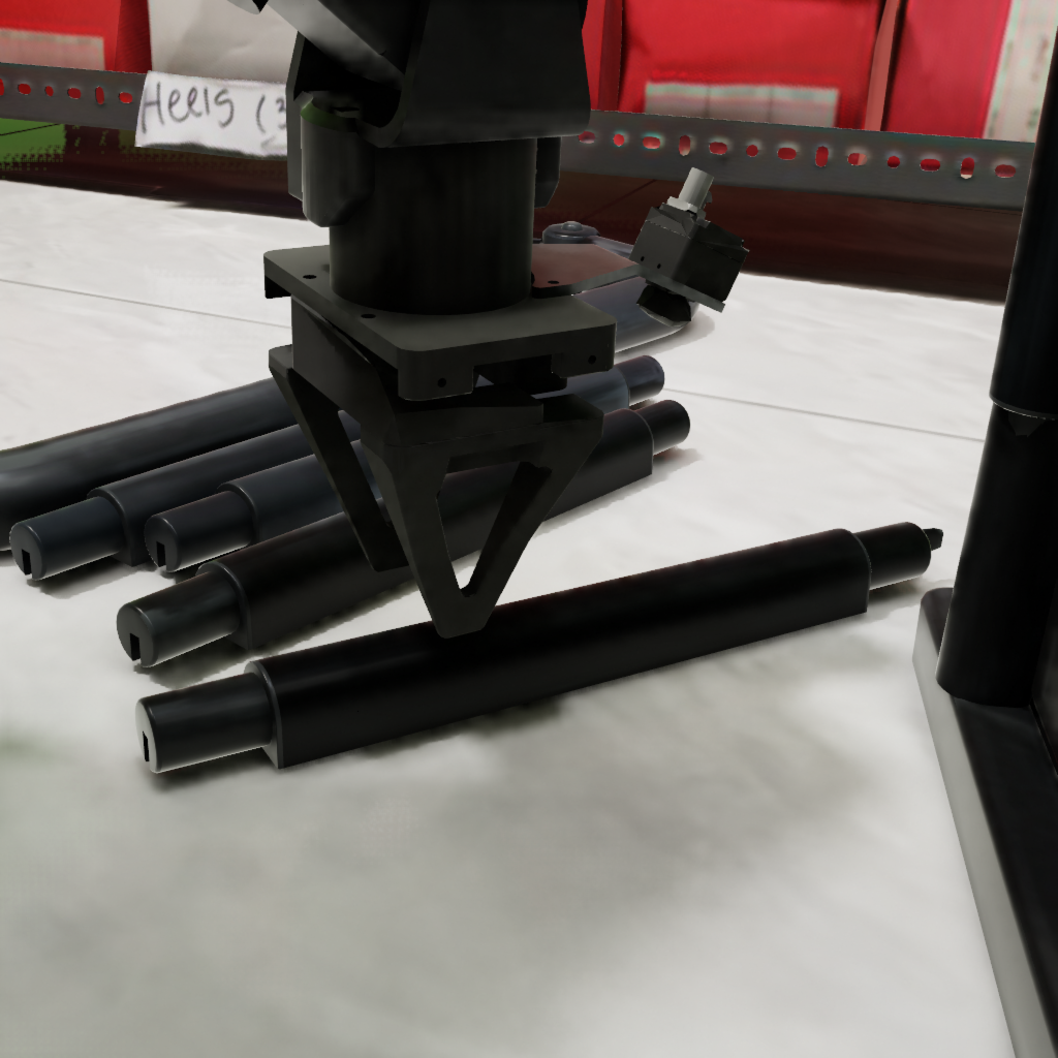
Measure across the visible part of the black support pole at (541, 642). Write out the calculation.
Real size ≈ 3.2 cm
Edges: (531, 597), (554, 695)
Size in the image = √((554 - 531)² + (695 - 597)²) = 101 px
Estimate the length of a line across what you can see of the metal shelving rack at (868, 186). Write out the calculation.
Real size ≈ 4.2 cm
Edges: (794, 191), (799, 125)
Size in the image = √((799 - 794)² + (191 - 125)²) = 66 px
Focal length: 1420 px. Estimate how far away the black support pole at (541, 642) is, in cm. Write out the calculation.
Distance from the camera = focal length × real size / size in the image = 1420 × 3.2 / 101 = 45.0 cm
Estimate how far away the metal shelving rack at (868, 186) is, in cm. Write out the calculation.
Distance from the camera = focal length × real size / size in the image = 1420 × 4.2 / 66 = 90.4 cm
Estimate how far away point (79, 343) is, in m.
0.77
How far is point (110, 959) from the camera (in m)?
0.34
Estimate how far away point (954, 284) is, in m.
0.98
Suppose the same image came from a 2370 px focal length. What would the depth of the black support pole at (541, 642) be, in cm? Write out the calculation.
Distance from the camera = focal length × real size / size in the image = 2370 × 3.2 / 101 = 75.1 cm
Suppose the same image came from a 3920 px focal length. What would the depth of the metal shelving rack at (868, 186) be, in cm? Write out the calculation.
Distance from the camera = focal length × real size / size in the image = 3920 × 4.2 / 66 = 249.5 cm
